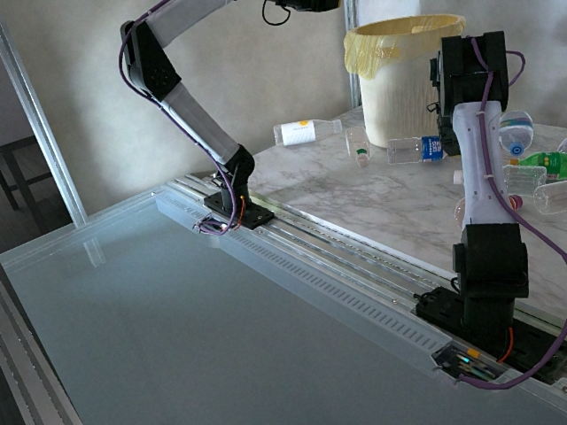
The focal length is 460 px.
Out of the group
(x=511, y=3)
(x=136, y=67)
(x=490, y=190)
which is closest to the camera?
(x=490, y=190)

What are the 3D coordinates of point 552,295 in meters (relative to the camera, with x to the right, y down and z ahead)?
(0.409, 0.126, 0.701)

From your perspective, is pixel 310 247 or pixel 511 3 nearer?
pixel 310 247

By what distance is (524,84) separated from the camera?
1244mm

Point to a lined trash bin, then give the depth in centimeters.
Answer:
(410,36), 107.9 centimeters

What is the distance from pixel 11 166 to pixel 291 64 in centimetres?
141.9

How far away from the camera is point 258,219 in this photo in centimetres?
101.4

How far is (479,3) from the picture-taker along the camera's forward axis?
124.0 cm

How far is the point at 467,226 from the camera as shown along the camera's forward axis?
610 millimetres

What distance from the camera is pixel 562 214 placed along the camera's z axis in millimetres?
877

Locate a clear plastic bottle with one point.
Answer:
(358, 148)

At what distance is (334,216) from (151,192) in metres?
0.52

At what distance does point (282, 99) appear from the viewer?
1481 mm

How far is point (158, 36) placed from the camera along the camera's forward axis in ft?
2.68

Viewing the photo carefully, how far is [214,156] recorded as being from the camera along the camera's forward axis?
0.97 m

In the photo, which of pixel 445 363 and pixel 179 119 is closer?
pixel 445 363

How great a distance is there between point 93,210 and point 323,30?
0.92 m

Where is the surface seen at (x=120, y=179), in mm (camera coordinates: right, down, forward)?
(-424, -87, 1201)

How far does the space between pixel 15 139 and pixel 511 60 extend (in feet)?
6.51
